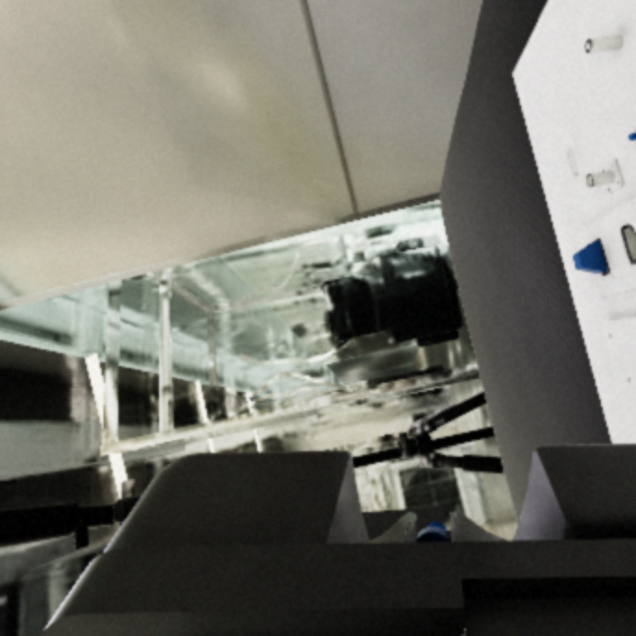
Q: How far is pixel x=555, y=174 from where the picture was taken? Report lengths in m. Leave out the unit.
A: 0.311
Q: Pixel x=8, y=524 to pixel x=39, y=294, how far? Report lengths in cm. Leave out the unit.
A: 93.8
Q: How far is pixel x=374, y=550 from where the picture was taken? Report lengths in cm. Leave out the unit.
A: 3.9
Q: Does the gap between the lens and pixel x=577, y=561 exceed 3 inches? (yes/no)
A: no
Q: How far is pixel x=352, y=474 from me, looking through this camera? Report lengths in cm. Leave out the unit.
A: 5.2
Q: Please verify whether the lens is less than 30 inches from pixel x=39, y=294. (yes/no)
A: no
